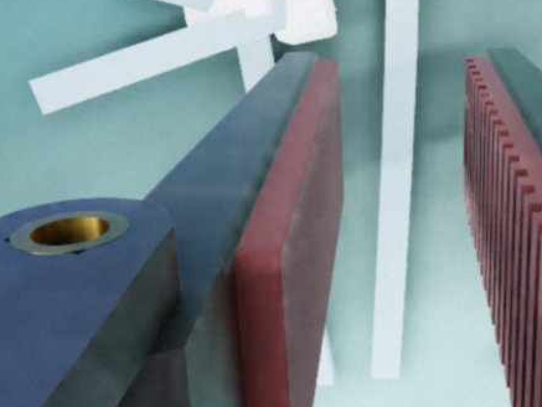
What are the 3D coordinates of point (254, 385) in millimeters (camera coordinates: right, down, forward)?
(-1, 13, 61)

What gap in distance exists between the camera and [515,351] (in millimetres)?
72

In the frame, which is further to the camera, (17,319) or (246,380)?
(246,380)

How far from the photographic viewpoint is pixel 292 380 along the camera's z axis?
63mm

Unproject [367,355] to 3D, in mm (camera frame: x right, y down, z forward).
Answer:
(17, 26, 147)

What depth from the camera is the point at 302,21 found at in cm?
12.8

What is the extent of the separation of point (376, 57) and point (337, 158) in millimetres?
26

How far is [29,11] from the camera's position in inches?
5.55

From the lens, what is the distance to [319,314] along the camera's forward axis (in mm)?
85

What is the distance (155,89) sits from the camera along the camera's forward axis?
141mm

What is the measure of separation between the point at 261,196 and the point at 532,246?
0.021 m

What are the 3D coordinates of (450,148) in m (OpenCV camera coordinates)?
(0.029, -0.009, 0.137)

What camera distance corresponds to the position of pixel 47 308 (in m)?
0.039

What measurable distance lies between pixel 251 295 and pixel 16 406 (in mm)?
28

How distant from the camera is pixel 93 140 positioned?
0.145 meters

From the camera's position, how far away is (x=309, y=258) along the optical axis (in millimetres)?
77

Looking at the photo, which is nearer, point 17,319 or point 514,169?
point 17,319

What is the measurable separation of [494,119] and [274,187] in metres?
0.028

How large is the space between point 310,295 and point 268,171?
0.47 inches
